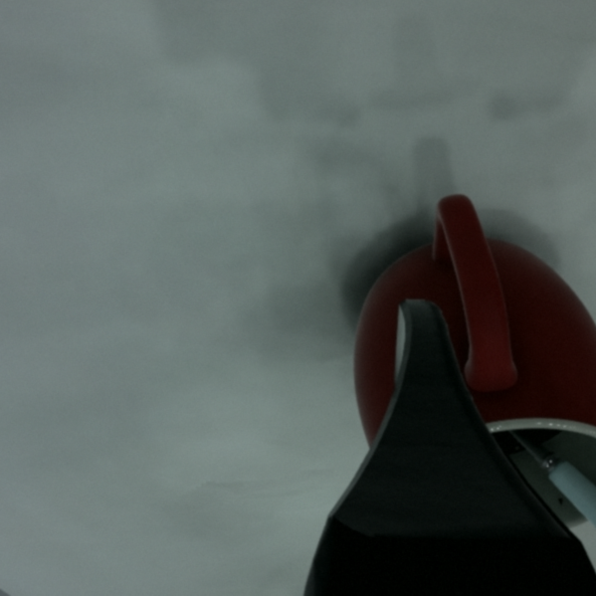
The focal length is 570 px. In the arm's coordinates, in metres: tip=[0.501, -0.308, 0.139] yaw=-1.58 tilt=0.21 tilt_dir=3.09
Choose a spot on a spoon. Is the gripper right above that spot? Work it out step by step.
Spoon: at (566, 484)
Where the gripper would land: (445, 115)
Offset right in the image ≈ 0.035 m
Offset up in the image ≈ -0.088 m
Image right, in the arm's axes = (cos(yaw), sin(yaw)) = (cos(-1.58), sin(-1.58)) = (-0.009, -1.000)
Image up, in the arm's axes = (-sin(yaw), cos(yaw)) = (1.000, -0.009)
Move = offset right × image right + offset up × image up = 0.035 × (-0.009, -1.000) + (-0.088) × (1.000, -0.009) = (-0.088, -0.034) m
New position = tip + move = (0.501, -0.308) + (-0.088, -0.034) = (0.413, -0.342) m
Distance to move = √((-0.088)² + (-0.034)²) = 0.094 m
Lined up (within 0.02 m)? 0.094 ≥ 0.02, so no
